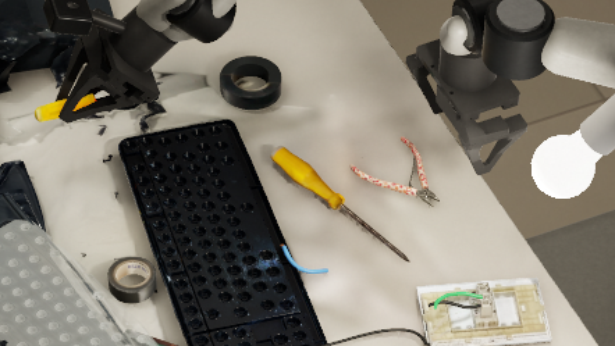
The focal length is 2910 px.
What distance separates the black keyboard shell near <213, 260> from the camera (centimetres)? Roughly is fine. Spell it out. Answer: Two hundred ninety-six centimetres.
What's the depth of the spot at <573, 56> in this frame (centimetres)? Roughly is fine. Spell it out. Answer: Two hundred sixty-six centimetres.
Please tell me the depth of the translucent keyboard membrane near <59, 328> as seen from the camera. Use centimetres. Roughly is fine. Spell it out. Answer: Two hundred eighty-eight centimetres.
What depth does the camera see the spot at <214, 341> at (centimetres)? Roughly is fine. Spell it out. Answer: Two hundred eighty-eight centimetres.
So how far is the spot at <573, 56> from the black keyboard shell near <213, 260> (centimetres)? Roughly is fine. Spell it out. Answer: Fifty centimetres.
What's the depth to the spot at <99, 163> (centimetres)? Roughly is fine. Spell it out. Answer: Three hundred seven centimetres.
